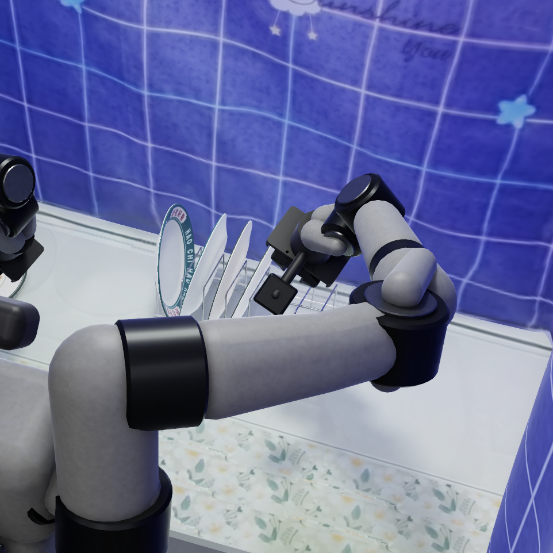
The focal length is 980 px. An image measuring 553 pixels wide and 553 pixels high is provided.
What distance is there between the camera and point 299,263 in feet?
4.011

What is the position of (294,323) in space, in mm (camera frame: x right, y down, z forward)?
(14, 38, 786)

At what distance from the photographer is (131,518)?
2.549 ft

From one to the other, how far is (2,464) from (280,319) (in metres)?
0.248

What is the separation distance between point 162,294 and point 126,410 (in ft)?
2.467

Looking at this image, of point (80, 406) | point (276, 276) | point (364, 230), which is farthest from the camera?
point (276, 276)

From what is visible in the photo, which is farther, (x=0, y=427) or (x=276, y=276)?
(x=276, y=276)

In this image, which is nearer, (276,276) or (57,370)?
(57,370)

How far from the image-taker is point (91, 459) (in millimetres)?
739

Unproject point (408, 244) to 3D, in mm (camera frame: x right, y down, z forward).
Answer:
(129, -31, 957)

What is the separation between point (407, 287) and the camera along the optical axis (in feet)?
2.711

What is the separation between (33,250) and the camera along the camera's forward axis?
1345mm

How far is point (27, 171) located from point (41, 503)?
0.496m

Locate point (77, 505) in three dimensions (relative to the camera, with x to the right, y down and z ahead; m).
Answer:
(-0.156, 0.179, 0.767)

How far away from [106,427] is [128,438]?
22 millimetres

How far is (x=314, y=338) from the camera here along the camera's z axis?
781mm

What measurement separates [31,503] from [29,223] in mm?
549

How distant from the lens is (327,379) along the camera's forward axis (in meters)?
0.788

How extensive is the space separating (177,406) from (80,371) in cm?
7.7

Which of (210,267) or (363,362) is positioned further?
(210,267)

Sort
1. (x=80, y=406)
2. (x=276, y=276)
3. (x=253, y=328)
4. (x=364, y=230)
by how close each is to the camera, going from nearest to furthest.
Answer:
1. (x=80, y=406)
2. (x=253, y=328)
3. (x=364, y=230)
4. (x=276, y=276)

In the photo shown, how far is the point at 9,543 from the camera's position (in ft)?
2.815

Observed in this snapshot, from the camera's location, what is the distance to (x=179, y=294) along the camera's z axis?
1537 mm
